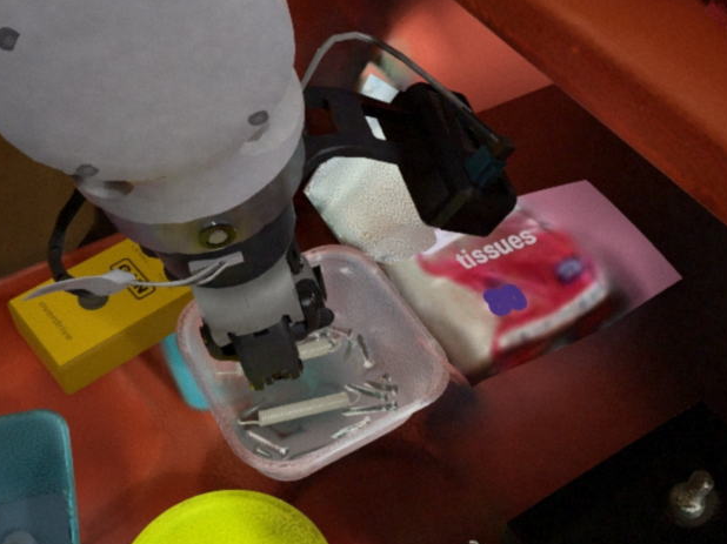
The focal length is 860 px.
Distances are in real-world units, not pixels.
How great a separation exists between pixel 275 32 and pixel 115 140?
4.8cm

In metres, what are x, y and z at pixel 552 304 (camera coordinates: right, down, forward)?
(0.103, 0.018, 0.470)

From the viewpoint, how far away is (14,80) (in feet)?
0.626

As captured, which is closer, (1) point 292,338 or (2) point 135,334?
(1) point 292,338

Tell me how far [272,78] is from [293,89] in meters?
0.068

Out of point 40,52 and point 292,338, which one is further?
point 292,338

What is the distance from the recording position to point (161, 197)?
254 millimetres

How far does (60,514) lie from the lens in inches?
16.66

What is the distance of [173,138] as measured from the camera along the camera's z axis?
0.719 ft

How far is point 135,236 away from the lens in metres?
0.289

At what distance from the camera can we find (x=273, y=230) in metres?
0.316

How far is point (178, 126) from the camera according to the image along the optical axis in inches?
8.51

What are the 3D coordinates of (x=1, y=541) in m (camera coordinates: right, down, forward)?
(-0.172, 0.128, 0.413)

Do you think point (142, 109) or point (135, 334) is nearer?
point (142, 109)

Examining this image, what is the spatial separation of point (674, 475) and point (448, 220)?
180 mm

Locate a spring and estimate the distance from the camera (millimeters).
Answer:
[319,349], 448 millimeters

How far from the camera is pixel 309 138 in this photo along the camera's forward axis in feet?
1.054

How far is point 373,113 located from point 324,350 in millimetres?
146
